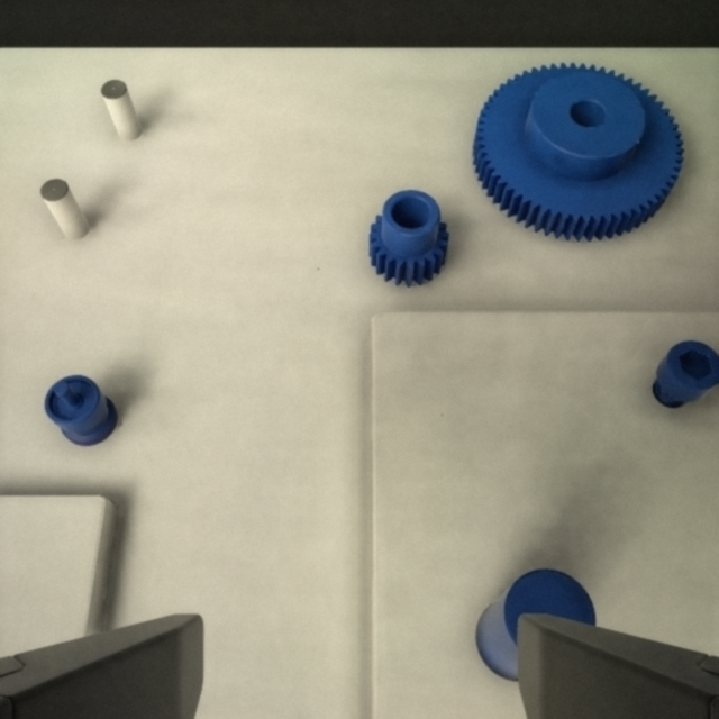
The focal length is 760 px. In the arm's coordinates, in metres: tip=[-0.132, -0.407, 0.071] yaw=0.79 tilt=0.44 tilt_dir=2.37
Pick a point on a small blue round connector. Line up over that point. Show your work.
Small blue round connector: at (80, 420)
Going straight down, the gripper lands at: (361, 682)
Gap right in the picture ≈ -0.069 m
Gap up in the picture ≈ 0.058 m
Picture right, in the arm's axes = (cos(yaw), sin(yaw)) = (cos(0.79), sin(0.79)) = (0.704, 0.710)
Picture up, in the arm's axes = (-sin(yaw), cos(yaw)) = (-0.710, 0.704)
Move = gap right × picture right + gap up × picture up = -0.069 × (0.704, 0.710) + 0.058 × (-0.710, 0.704) = (-0.090, -0.008) m
Goal = tip + move = (-0.132, -0.407) + (-0.090, -0.008) = (-0.222, -0.415) m
Length of the move = √((-0.090)² + (-0.008)²) = 0.090 m
Lined up before the move (within 0.02 m)? 0.090 ≥ 0.02, so no
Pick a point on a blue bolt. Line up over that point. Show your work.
Blue bolt: at (697, 375)
Going straight down, the gripper lands at: (361, 682)
Gap right in the picture ≈ 0.080 m
Gap up in the picture ≈ 0.066 m
Picture right, in the arm's axes = (cos(yaw), sin(yaw)) = (cos(0.79), sin(0.79)) = (0.704, 0.710)
Picture up, in the arm's axes = (-sin(yaw), cos(yaw)) = (-0.710, 0.704)
Move = gap right × picture right + gap up × picture up = 0.080 × (0.704, 0.710) + 0.066 × (-0.710, 0.704) = (0.009, 0.103) m
Goal = tip + move = (-0.132, -0.407) + (0.009, 0.103) = (-0.123, -0.304) m
Length of the move = √(0.009² + 0.103²) = 0.103 m
Lined up before the move (within 0.02 m)? 0.103 ≥ 0.02, so no
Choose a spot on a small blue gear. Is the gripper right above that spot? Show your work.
Small blue gear: at (401, 249)
Going straight down, the gripper lands at: (361, 682)
Gap right in the picture ≈ 0.010 m
Gap up in the picture ≈ 0.109 m
Picture right, in the arm's axes = (cos(yaw), sin(yaw)) = (cos(0.79), sin(0.79)) = (0.704, 0.710)
Picture up, in the arm's axes = (-sin(yaw), cos(yaw)) = (-0.710, 0.704)
Move = gap right × picture right + gap up × picture up = 0.010 × (0.704, 0.710) + 0.109 × (-0.710, 0.704) = (-0.070, 0.084) m
Goal = tip + move = (-0.132, -0.407) + (-0.070, 0.084) = (-0.202, -0.323) m
Length of the move = √((-0.070)² + 0.084²) = 0.109 m
Lined up (within 0.02 m)? 0.109 ≥ 0.02, so no
